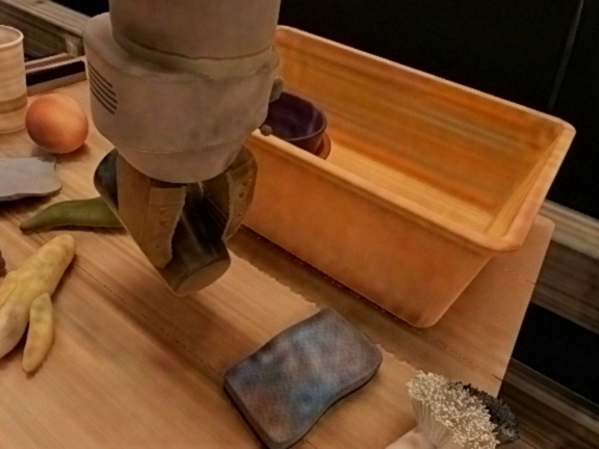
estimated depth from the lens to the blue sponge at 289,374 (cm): 33.0
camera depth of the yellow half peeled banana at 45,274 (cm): 35.0
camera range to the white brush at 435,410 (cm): 28.8
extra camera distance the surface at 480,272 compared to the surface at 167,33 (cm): 31.9
